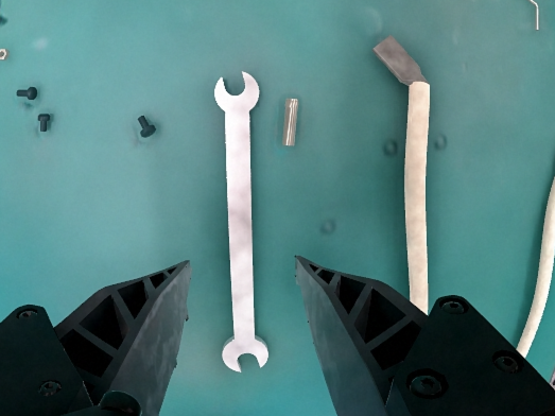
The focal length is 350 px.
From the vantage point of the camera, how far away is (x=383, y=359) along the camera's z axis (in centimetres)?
6.2

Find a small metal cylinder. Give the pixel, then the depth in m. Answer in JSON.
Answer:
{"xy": [289, 108], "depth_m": 0.132}

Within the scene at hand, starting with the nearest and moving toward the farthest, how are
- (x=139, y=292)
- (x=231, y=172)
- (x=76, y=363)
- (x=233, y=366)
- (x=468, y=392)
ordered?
(x=468, y=392) < (x=76, y=363) < (x=139, y=292) < (x=231, y=172) < (x=233, y=366)

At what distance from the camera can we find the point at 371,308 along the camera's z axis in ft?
0.267

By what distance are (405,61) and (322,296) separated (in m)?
0.105

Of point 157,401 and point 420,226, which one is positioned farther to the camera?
point 420,226

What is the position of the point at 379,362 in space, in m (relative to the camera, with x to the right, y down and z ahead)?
(0.020, 0.030, 0.062)

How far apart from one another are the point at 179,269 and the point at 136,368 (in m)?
0.045

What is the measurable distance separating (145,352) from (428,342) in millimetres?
54

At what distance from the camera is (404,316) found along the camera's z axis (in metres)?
0.068

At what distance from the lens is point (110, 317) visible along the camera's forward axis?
0.075 meters

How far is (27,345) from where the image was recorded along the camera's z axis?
44 mm

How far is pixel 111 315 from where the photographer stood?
7.6 centimetres

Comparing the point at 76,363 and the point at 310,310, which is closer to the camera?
the point at 76,363

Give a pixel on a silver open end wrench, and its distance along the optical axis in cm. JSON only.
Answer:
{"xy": [243, 307], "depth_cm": 15.2}

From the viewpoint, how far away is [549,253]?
0.159 meters

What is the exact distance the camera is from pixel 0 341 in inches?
1.70

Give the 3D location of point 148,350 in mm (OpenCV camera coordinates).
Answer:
(-27, 31, 67)

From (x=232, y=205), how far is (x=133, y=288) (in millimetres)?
62
